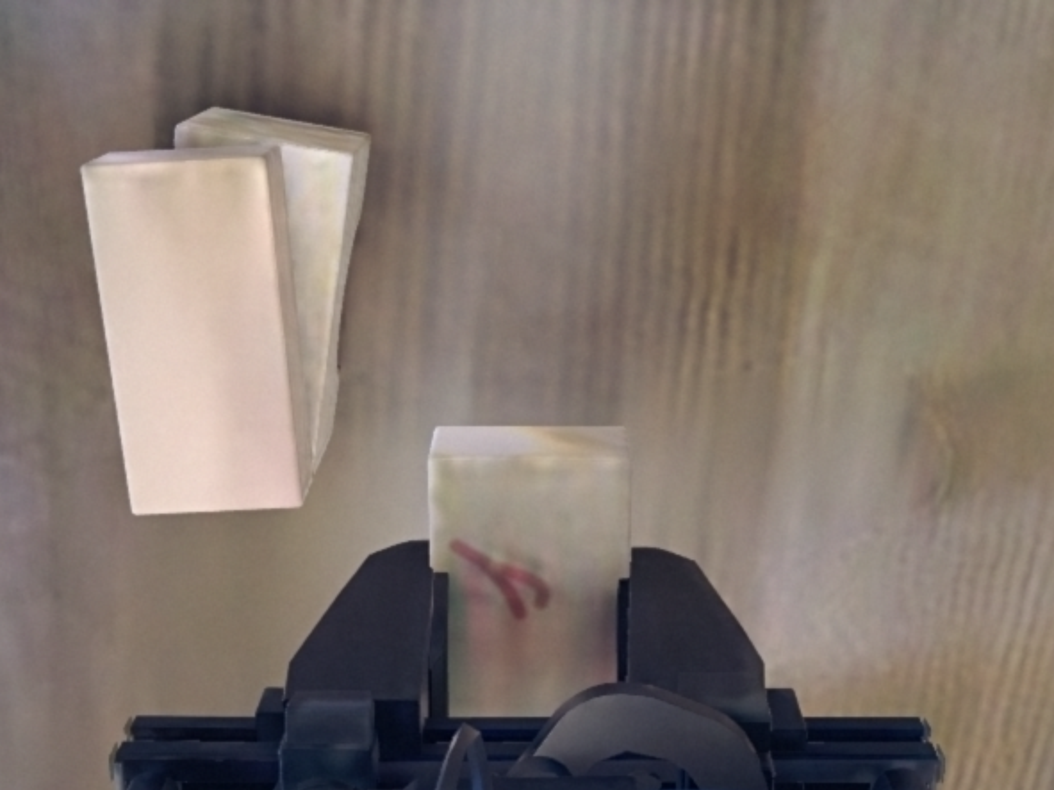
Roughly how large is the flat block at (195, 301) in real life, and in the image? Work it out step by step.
Physical size: about 6.0 cm
Opposite edges: (180, 150), (217, 511)
Size in pixels = sqrt((217 - 180)^2 + (511 - 150)^2) = 363 px
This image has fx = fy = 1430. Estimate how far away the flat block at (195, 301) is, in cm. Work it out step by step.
Distance from the camera = focal length * physical size / size in pixels = 1430 * 6.0 / 363 = 23.6 cm
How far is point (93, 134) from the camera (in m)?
0.266
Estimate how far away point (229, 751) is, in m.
0.174
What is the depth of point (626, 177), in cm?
26.9
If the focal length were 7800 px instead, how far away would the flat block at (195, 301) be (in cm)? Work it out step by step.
Distance from the camera = focal length * physical size / size in pixels = 7800 * 6.0 / 363 = 128.9 cm
